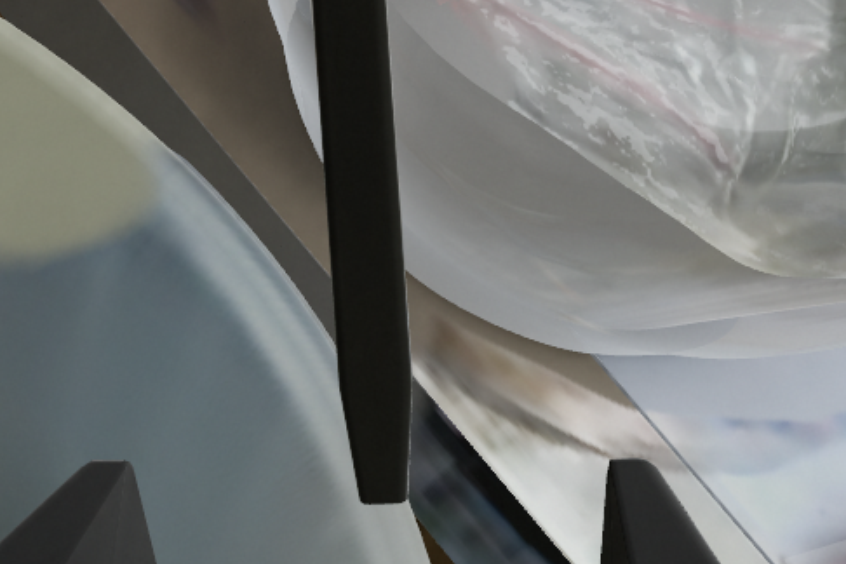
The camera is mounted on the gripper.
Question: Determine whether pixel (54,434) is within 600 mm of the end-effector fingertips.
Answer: Yes

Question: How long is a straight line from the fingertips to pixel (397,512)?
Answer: Pixel (397,512) sits 179 mm from the gripper's fingertips.

